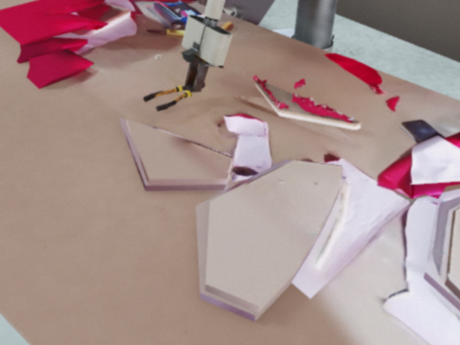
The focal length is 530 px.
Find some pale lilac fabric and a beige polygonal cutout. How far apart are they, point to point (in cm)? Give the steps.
Pale lilac fabric: at (367, 198), depth ≈ 113.0 cm
Beige polygonal cutout: at (280, 213), depth ≈ 102.9 cm
Difference across the image ≈ 19.2 cm
Depth difference = 113.0 − 102.9 = 10.1 cm
Straight-line distance = √(difference across the image² + depth difference²) = √(19.2² + 10.1²) = 21.7 cm
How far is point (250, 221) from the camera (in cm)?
100.8
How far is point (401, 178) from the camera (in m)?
1.183
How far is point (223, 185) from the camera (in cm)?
112.1
